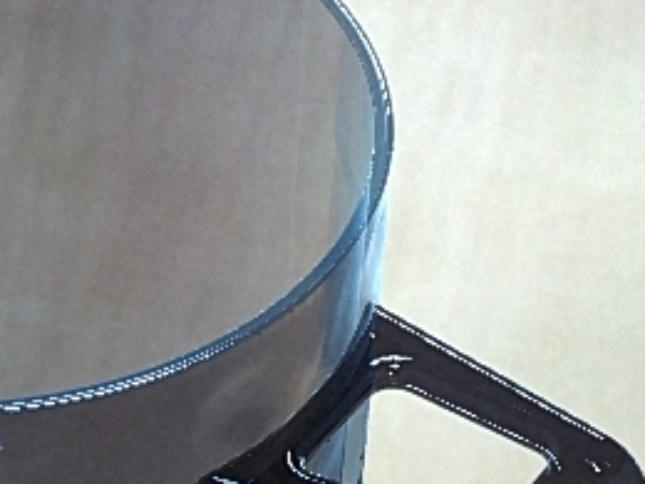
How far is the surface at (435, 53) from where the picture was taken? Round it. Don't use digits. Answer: fifty-two centimetres
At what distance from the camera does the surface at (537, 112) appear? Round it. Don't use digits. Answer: fifty-one centimetres
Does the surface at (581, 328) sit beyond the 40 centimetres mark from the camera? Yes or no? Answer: yes
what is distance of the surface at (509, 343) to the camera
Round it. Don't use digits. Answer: forty-eight centimetres
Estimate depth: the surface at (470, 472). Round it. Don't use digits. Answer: forty-six centimetres
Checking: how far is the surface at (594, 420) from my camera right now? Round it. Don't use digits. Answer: forty-seven centimetres
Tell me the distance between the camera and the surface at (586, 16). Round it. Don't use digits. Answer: fifty-three centimetres
